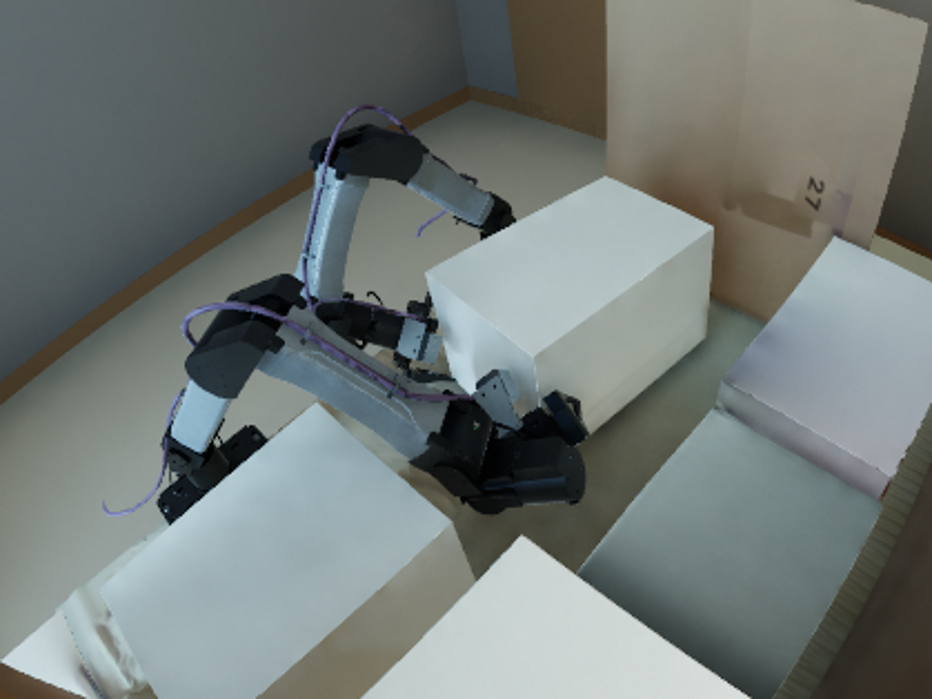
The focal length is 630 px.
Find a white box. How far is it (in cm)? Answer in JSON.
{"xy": [610, 323], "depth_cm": 77.4}
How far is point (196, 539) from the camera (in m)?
0.586
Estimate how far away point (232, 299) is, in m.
0.597
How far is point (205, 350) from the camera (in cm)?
53.5
